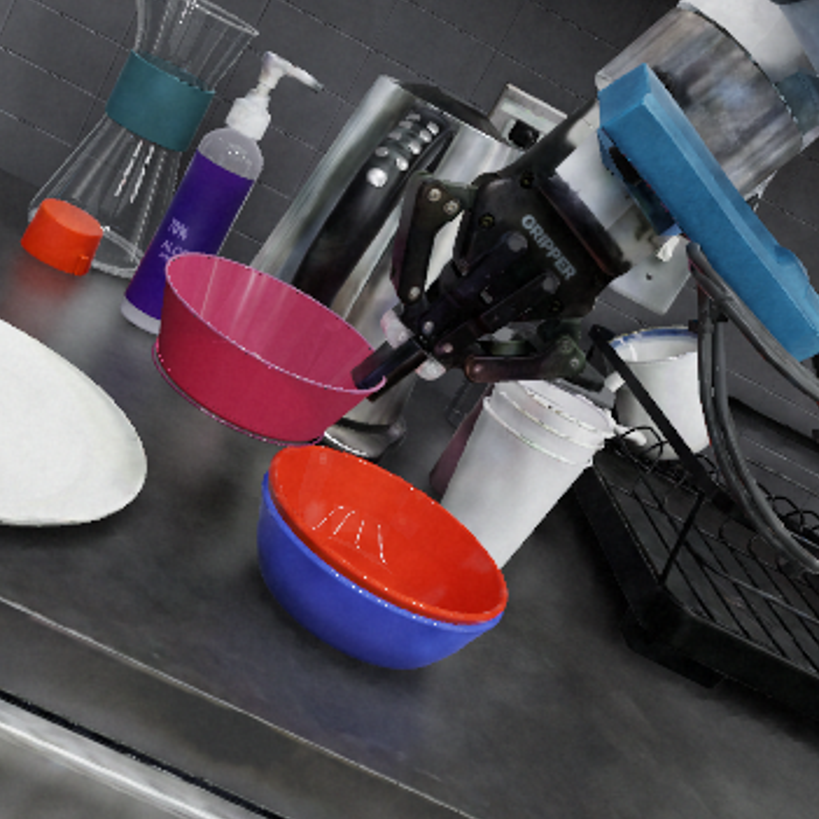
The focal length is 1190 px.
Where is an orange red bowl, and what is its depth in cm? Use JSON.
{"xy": [358, 535], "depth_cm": 67.4}
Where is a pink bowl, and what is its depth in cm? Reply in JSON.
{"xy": [278, 344], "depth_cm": 62.7}
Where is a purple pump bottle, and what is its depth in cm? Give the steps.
Location: (208, 225)
Endpoints: (144, 328), (242, 133)
Size in pixels = √((242 − 144)² + (328 − 133)²) = 218 px
Physical size ≈ 15.4 cm
Depth = focal length × physical size ÷ size in pixels = 1190 × 15.4 ÷ 218 = 84.1 cm
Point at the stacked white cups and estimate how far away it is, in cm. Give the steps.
Location: (500, 463)
Endpoints: (459, 461), (546, 513)
Size in pixels = √((546 − 459)² + (513 − 461)²) = 101 px
Physical size ≈ 6.3 cm
Depth = focal length × physical size ÷ size in pixels = 1190 × 6.3 ÷ 101 = 74.2 cm
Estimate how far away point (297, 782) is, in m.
0.511
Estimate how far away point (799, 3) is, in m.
0.426
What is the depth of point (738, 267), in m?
0.475
